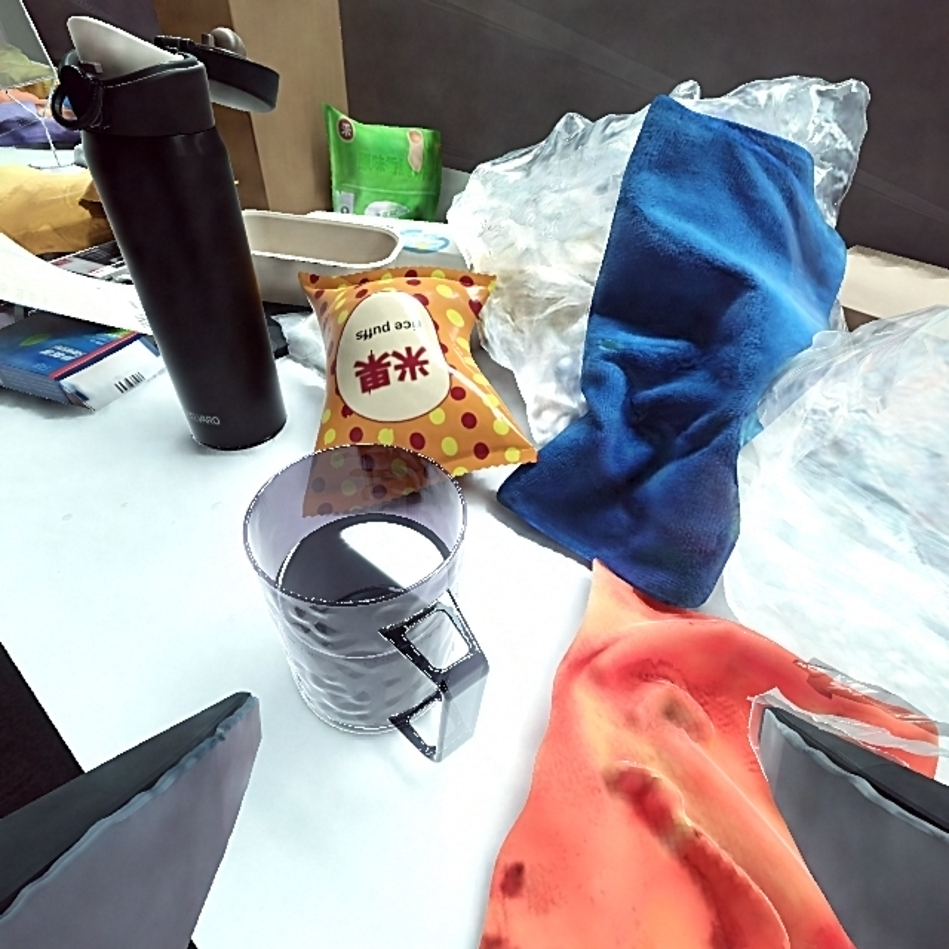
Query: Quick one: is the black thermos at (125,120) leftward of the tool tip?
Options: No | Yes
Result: Yes
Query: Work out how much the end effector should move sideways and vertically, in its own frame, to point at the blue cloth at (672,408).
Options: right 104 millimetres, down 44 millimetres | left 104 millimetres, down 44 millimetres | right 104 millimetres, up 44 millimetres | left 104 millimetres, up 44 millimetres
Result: right 104 millimetres, up 44 millimetres
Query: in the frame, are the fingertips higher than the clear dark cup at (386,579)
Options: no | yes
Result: no
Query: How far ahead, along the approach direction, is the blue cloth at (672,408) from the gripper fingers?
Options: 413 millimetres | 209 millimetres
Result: 209 millimetres
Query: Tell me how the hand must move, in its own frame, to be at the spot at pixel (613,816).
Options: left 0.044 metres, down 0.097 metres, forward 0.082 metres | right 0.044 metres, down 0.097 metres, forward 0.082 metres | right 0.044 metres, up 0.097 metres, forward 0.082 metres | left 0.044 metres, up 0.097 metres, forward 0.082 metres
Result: right 0.044 metres, down 0.097 metres, forward 0.082 metres
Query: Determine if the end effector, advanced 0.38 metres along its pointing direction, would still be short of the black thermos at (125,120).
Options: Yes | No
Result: No
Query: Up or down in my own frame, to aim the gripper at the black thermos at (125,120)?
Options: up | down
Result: up
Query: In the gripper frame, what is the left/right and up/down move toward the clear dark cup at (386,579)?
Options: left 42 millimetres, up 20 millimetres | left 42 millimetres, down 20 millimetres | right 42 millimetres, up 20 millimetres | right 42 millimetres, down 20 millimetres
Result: left 42 millimetres, down 20 millimetres
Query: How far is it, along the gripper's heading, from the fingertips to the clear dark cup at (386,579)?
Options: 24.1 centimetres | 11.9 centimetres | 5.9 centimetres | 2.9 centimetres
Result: 11.9 centimetres
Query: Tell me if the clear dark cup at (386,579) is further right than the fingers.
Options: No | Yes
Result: No
